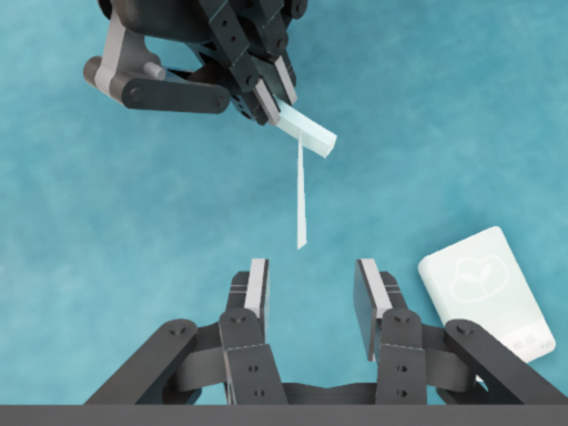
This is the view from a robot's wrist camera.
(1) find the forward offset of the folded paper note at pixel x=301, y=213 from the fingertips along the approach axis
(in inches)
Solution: 2.7 inches
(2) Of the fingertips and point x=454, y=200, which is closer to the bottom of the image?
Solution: The fingertips
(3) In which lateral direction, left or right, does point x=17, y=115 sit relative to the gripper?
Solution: Left
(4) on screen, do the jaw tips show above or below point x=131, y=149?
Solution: Below
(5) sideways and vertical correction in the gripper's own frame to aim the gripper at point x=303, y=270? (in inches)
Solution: Right by 0.1 inches, down by 2.3 inches
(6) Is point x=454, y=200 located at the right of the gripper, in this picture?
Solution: Yes
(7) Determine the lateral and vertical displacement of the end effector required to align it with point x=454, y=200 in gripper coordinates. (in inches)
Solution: Right by 4.0 inches, down by 0.8 inches
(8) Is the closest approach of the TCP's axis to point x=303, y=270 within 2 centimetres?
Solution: No
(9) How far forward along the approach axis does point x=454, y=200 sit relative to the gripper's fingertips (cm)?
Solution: 14.2 centimetres
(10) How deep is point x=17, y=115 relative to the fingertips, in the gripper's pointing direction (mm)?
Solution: 175 millimetres
